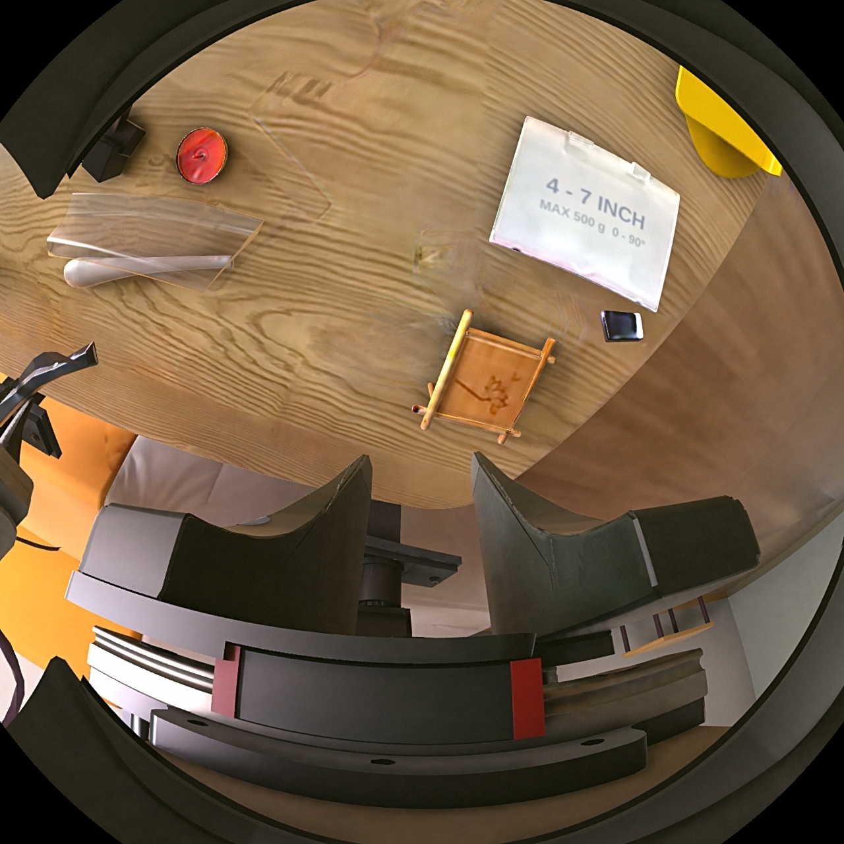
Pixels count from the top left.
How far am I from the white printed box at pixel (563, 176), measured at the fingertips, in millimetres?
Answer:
151 mm.
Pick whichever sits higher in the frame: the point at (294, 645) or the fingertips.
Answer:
The fingertips.
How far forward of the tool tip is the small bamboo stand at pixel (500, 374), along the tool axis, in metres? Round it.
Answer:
0.09 m.
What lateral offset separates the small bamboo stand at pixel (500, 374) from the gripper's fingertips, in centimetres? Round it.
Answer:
Right 6 cm.
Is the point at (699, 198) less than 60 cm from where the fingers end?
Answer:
Yes.
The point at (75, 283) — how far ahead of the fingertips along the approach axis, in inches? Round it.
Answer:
4 in.
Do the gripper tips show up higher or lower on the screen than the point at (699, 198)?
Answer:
Lower.
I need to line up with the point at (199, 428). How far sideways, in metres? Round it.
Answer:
Left 0.21 m.
